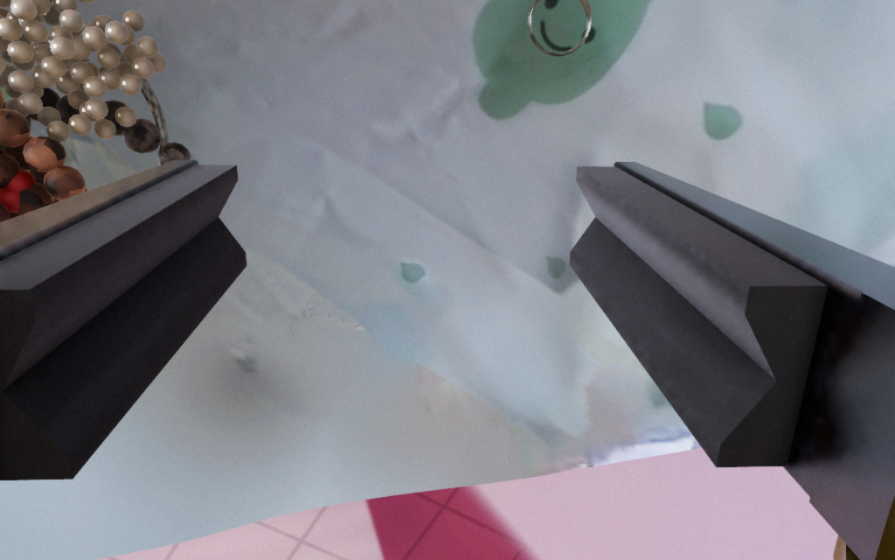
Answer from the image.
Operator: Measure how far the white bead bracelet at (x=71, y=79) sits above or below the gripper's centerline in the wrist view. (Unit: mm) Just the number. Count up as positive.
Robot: 24
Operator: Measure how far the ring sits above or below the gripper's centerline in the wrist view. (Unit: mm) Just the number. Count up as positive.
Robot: 42
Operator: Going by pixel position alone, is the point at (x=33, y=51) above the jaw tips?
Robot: yes
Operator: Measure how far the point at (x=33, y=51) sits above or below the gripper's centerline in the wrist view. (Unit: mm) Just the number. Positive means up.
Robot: 31
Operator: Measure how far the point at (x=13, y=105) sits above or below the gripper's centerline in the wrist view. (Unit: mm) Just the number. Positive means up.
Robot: 18
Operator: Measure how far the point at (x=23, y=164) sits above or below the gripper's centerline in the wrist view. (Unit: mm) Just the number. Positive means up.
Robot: 3
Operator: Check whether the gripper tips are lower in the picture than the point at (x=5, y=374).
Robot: no
